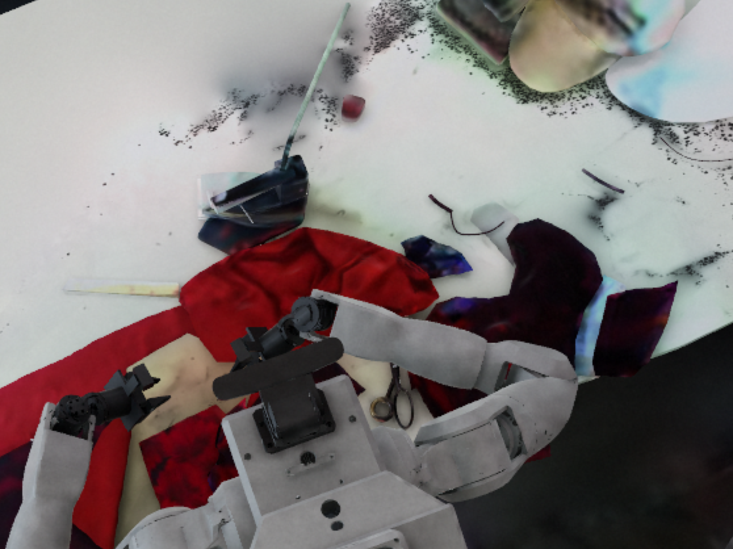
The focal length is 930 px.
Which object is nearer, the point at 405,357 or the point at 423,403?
the point at 405,357

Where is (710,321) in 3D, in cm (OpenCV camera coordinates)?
(72.8, 10.3, 208.3)

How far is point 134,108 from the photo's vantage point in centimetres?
223.9

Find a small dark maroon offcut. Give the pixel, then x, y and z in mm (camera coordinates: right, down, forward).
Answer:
(645,317), at (586, 94, 2049)

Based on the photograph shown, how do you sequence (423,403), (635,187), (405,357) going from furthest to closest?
1. (635,187)
2. (423,403)
3. (405,357)

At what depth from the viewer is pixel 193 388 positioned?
1972 mm

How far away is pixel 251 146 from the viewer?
2209 millimetres

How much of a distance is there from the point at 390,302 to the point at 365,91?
0.58 metres

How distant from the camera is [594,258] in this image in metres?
2.11

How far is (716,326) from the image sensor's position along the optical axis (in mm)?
2079

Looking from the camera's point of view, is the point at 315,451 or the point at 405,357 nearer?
the point at 315,451

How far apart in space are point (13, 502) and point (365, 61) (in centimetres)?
130.9

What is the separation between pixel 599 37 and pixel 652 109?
209mm

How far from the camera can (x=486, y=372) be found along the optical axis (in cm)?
169.1

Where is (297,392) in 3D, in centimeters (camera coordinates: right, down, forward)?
(-8.8, 14.9, 117.0)

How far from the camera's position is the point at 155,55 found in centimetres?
230.0

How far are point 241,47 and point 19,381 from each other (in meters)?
0.97

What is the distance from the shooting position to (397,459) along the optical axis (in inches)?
49.76
